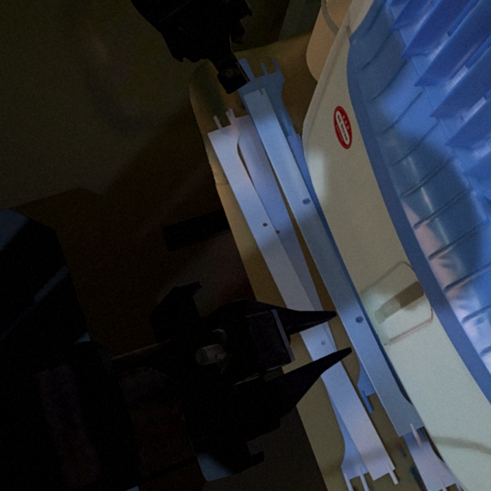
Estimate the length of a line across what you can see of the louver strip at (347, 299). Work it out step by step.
True span ~ 46.1 cm
Endpoints: (250, 93), (410, 432)
Span in the image = sqrt((410 - 250)**2 + (432 - 93)**2) = 375 px
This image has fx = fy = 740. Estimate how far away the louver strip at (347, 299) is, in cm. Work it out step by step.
Depth = focal length * true span / span in the image = 740 * 46.1 / 375 = 91.0 cm
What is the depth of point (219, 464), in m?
0.399
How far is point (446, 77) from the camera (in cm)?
58.9
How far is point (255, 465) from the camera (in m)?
0.376
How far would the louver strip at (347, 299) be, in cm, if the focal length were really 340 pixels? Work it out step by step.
Depth = focal length * true span / span in the image = 340 * 46.1 / 375 = 41.8 cm
